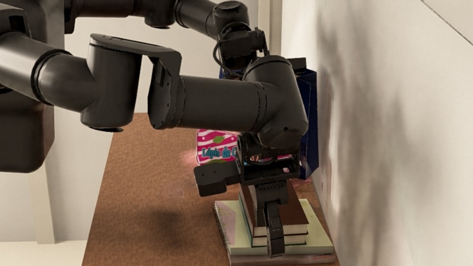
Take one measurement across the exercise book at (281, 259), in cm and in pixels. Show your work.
Real size ≈ 20.4 cm
Opposite edges: (229, 260), (335, 259)
Apparent size = √((335 − 229)² + (260 − 259)²) = 106 px
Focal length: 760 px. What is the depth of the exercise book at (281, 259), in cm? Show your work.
Depth = focal length × real size / apparent size = 760 × 20.4 / 106 = 146.3 cm
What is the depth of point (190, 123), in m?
1.074
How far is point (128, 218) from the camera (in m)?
1.674
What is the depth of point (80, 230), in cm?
306.5
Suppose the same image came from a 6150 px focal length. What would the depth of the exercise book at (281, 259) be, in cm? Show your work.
Depth = focal length × real size / apparent size = 6150 × 20.4 / 106 = 1183.6 cm
